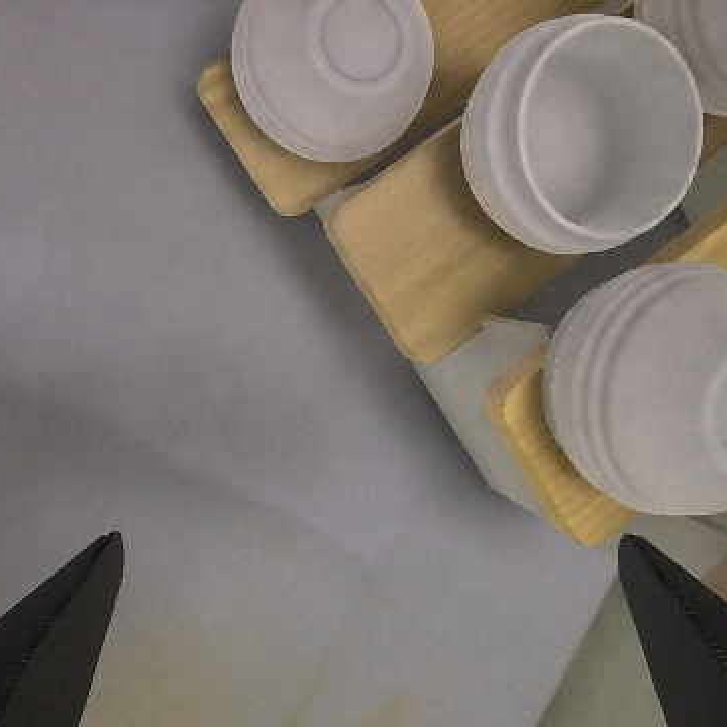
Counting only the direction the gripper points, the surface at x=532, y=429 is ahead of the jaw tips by eighty-two millimetres.
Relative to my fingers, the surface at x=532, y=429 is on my right.
